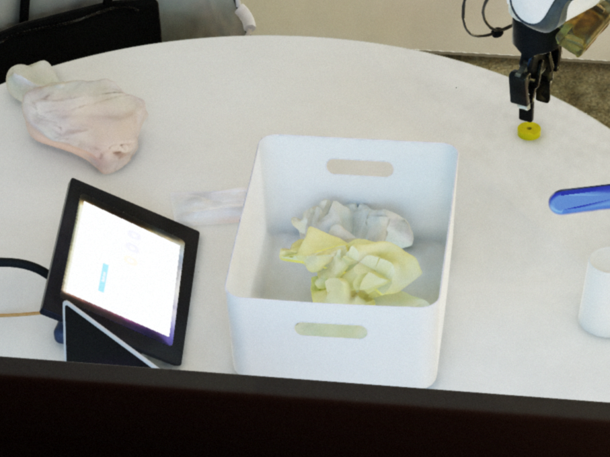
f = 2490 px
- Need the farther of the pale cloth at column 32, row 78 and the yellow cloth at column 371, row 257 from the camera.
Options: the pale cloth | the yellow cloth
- the pale cloth
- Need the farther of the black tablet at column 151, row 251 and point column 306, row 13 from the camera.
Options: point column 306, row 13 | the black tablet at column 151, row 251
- point column 306, row 13
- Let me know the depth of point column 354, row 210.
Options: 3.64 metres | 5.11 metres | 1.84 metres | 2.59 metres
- 3.64 metres
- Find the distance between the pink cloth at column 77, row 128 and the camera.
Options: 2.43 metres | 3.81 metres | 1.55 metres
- 3.81 metres
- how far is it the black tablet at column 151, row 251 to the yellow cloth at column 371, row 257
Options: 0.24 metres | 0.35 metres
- 0.35 metres
